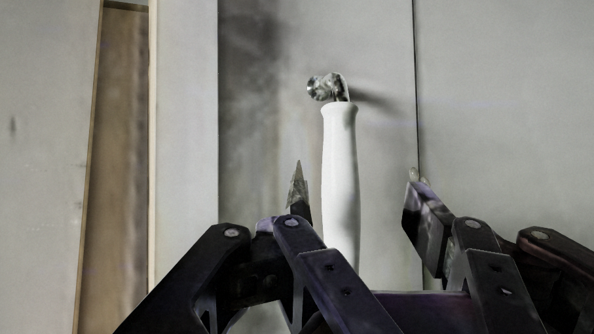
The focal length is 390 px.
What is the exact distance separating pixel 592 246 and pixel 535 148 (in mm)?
91

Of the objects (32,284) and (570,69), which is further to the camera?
(570,69)

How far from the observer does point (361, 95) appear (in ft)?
0.762

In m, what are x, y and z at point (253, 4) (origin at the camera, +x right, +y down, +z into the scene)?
(-0.024, -0.089, 0.211)

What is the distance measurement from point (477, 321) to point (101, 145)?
321 millimetres

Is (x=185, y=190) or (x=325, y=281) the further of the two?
(x=185, y=190)

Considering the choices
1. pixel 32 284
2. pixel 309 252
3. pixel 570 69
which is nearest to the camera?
pixel 309 252

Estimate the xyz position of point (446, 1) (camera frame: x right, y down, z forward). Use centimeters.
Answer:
(10.0, -11.1, 26.4)

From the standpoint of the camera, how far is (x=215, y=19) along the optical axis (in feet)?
0.596

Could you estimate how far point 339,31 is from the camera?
230mm

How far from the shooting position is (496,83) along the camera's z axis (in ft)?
0.906

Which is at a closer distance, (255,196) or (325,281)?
(325,281)

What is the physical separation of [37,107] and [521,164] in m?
0.369

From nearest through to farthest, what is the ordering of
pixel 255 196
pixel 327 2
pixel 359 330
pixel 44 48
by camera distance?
1. pixel 359 330
2. pixel 255 196
3. pixel 327 2
4. pixel 44 48

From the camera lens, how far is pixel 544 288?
0.118 m

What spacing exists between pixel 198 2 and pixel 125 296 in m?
0.216

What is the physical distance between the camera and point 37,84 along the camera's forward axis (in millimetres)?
313

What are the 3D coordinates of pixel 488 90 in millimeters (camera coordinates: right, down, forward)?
(133, -53, 273)

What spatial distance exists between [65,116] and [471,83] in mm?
308

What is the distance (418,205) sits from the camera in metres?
0.152

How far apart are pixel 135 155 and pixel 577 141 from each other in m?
0.356

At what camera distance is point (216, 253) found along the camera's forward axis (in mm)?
105

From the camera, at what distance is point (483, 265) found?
0.323 ft
